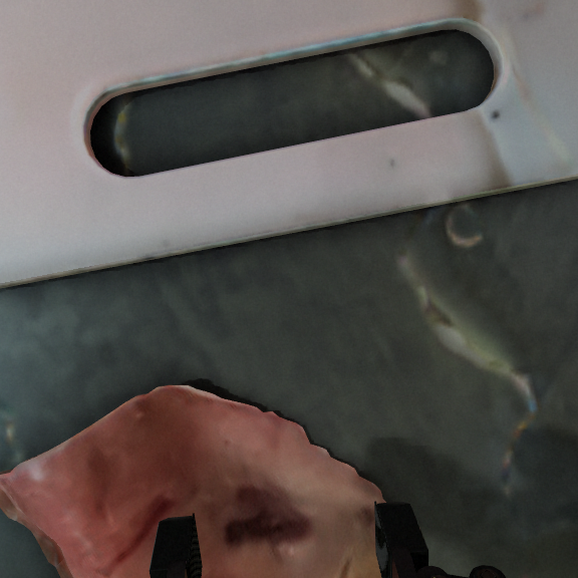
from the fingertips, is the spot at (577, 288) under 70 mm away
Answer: no
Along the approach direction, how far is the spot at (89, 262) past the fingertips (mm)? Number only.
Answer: 84
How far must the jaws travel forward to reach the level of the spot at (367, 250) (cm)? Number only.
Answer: 9.4
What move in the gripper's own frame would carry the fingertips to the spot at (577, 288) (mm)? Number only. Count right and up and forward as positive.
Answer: (109, 28, 87)
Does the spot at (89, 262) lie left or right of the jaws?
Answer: left
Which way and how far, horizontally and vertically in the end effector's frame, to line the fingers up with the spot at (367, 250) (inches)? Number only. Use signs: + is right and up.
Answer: (1.3, 1.6)
